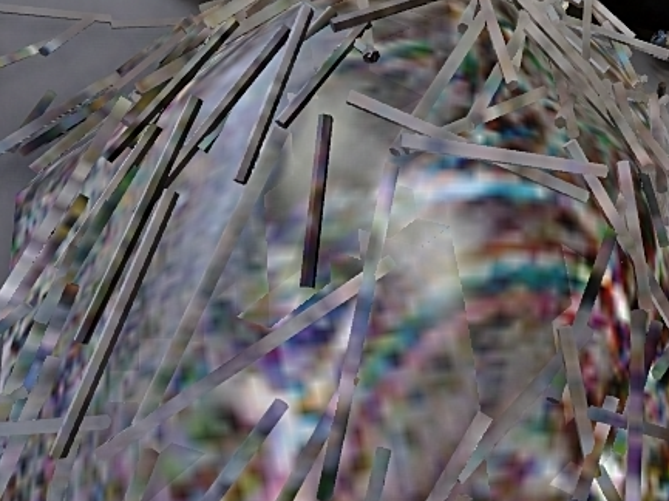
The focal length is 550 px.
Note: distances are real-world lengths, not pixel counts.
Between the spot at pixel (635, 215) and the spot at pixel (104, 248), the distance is 3.0 inches.
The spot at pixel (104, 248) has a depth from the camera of 3.6 inches.
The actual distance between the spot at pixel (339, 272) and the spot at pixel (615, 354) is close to 1.5 inches.
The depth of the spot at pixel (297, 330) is 2.6 inches.
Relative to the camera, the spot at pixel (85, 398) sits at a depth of 2.8 inches.
